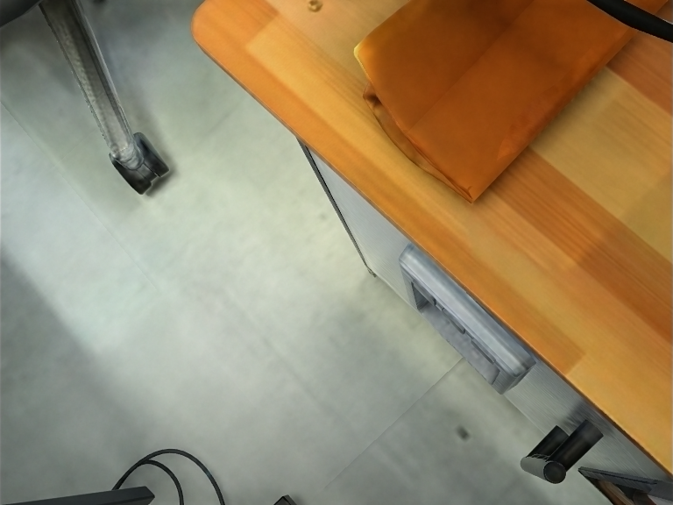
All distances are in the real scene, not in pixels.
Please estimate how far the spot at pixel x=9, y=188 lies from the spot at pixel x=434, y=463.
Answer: Close to 28.2 inches.
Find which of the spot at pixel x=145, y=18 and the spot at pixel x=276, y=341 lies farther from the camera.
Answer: It would be the spot at pixel x=145, y=18.
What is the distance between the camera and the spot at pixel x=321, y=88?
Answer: I'd estimate 16.7 inches.
